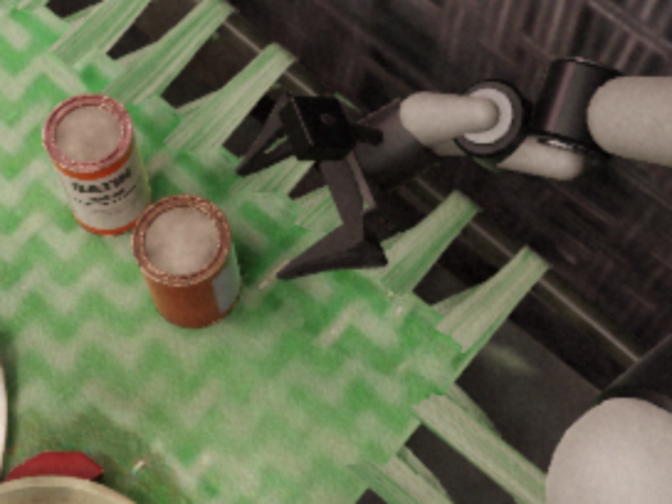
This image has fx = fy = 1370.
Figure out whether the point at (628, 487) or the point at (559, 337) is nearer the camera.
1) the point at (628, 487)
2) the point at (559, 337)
1
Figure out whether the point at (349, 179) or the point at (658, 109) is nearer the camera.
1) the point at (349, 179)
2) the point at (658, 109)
2
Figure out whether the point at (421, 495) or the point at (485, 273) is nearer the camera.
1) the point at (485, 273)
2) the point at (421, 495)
2
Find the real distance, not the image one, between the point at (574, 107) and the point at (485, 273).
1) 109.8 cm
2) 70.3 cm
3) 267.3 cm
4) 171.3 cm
2
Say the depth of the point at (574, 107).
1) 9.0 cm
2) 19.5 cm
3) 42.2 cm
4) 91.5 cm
4
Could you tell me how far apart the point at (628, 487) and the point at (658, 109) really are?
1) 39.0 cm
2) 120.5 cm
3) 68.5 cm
1
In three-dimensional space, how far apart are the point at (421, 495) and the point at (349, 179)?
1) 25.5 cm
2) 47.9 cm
1
